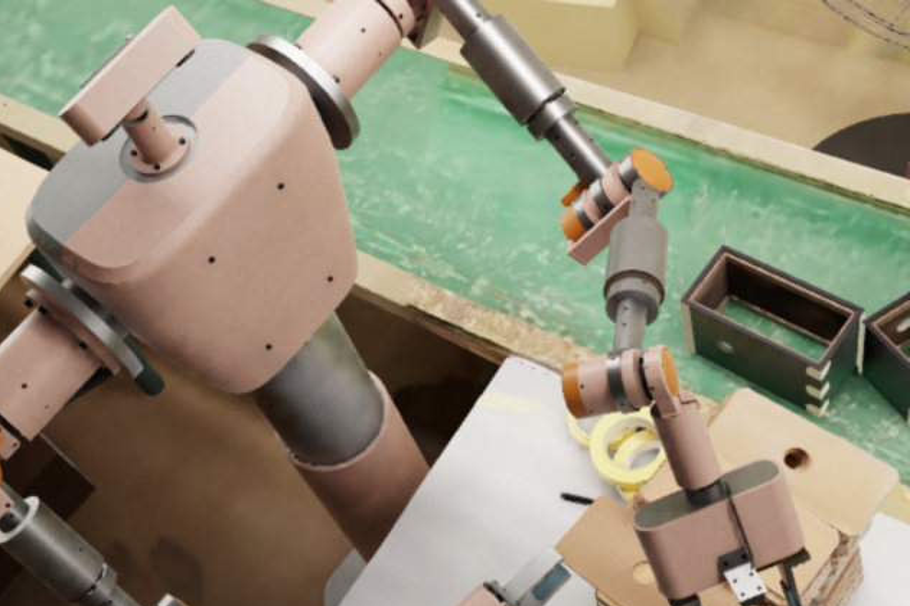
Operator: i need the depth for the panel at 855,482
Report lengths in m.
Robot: The image puts the panel at 855,482 at a depth of 1.34 metres.
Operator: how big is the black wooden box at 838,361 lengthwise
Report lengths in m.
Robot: The overall length of the black wooden box at 838,361 works out to 0.25 metres.
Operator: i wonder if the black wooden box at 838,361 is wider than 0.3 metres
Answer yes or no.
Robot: No
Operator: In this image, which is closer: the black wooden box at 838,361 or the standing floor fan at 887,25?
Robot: The black wooden box at 838,361 and the standing floor fan at 887,25 differ in depth, and the closer of them is the black wooden box.
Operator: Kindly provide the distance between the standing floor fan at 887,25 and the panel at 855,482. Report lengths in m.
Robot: Measured in 3D, the distance from the standing floor fan at 887,25 to the panel at 855,482 is 0.90 metres.
